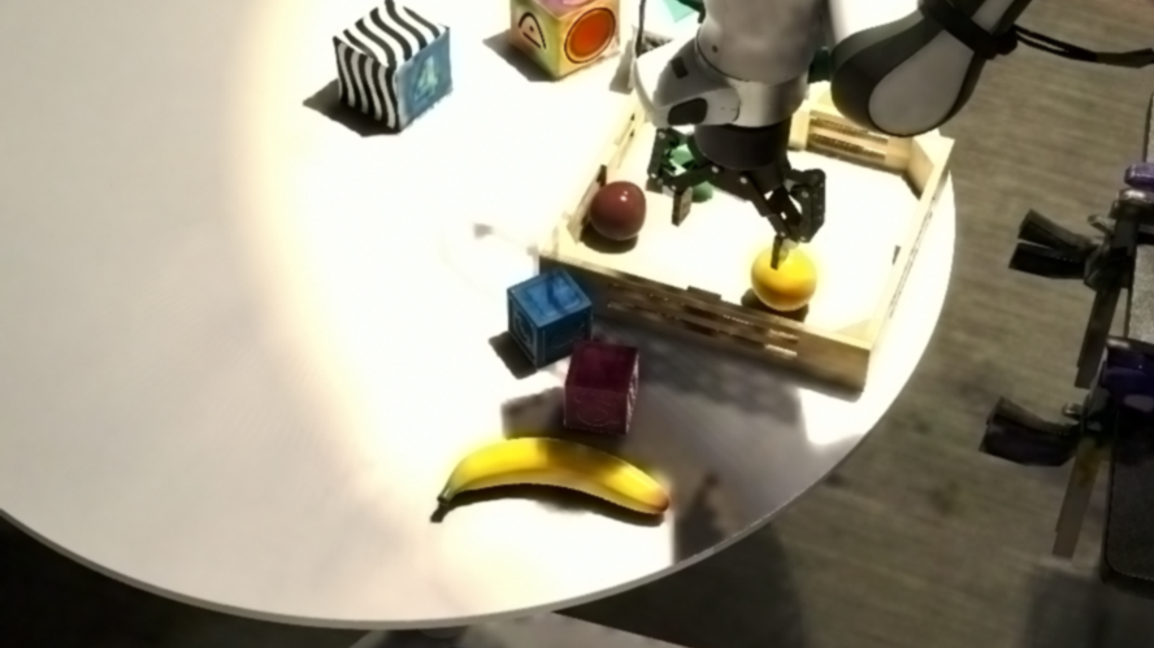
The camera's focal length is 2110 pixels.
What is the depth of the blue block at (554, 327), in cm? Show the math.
Real size ≈ 7.5 cm
Edge pixels: (532, 276), (567, 357)
Apparent size = √((567 − 532)² + (357 − 276)²) = 88 px
Distance = focal length × real size / apparent size = 2110 × 7.5 / 88 = 179.8 cm
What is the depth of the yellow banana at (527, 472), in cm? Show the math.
Real size ≈ 15.6 cm
Edge pixels: (453, 469), (649, 477)
Apparent size = √((649 − 453)² + (477 − 469)²) = 196 px
Distance = focal length × real size / apparent size = 2110 × 15.6 / 196 = 167.9 cm
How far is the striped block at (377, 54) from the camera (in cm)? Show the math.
Real size ≈ 12.4 cm
Edge pixels: (338, 34), (449, 93)
Apparent size = √((449 − 338)² + (93 − 34)²) = 126 px
Distance = focal length × real size / apparent size = 2110 × 12.4 / 126 = 207.7 cm
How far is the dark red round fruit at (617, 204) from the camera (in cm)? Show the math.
Real size ≈ 5.3 cm
Edge pixels: (617, 180), (617, 240)
Apparent size = 240 − 180 = 60 px
Distance = focal length × real size / apparent size = 2110 × 5.3 / 60 = 186.4 cm
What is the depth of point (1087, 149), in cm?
309.5
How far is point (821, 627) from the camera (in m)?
2.502
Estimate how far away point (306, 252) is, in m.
1.873
